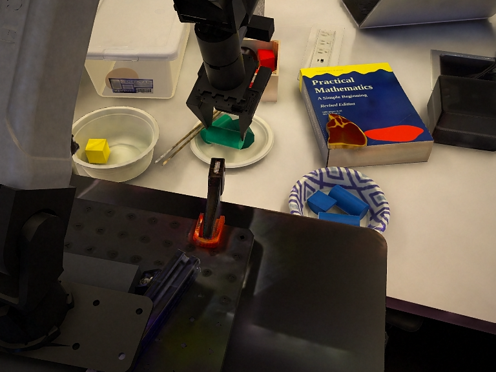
Give me the width of the brown toy steak at (351, 132), please.
Answer:
Looks like 2.4 inches.
Would you mind estimating how wide the yellow block at (99, 149) is?
Answer:
Probably around 1.8 inches.
How far is the blue block at (346, 201) from me, looking through this camera?
Answer:
Estimated at 27.0 inches.
